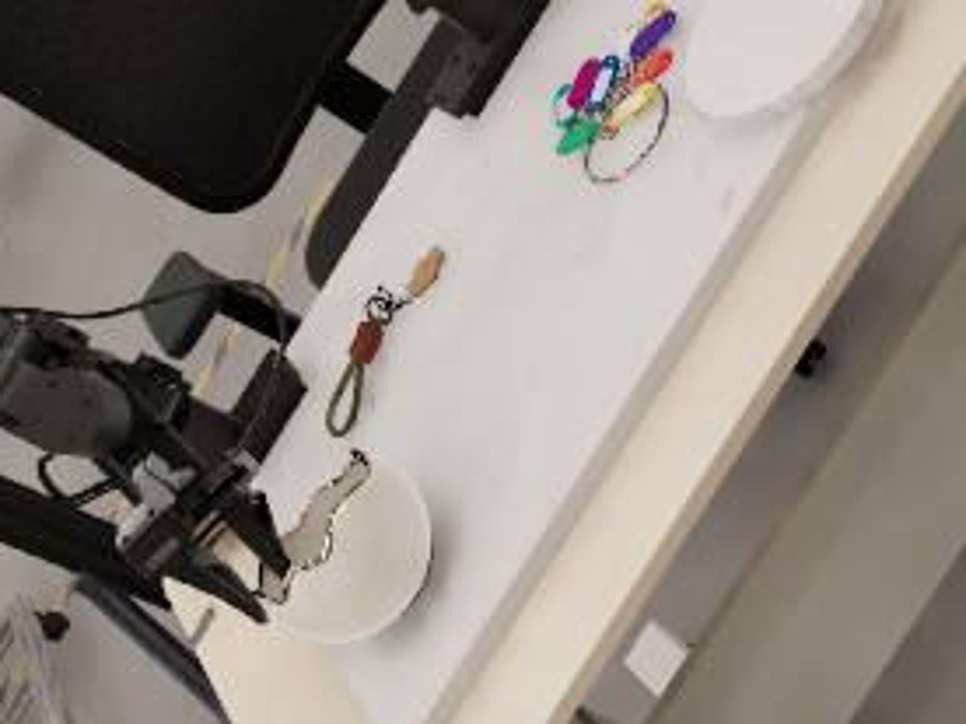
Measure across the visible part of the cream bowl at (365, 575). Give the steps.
Actual size ≈ 12.7 cm
Opposite edges: (296, 632), (413, 486)
Size in pixels = √((413 - 296)² + (632 - 486)²) = 187 px
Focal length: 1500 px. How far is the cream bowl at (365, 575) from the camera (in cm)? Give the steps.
Depth = focal length × actual size / size in pixels = 1500 × 12.7 / 187 = 101.9 cm
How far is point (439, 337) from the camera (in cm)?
119.8
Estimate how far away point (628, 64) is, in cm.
114.9
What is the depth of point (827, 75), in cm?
95.1
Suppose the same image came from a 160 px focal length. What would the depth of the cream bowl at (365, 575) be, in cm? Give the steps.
Depth = focal length × actual size / size in pixels = 160 × 12.7 / 187 = 10.9 cm
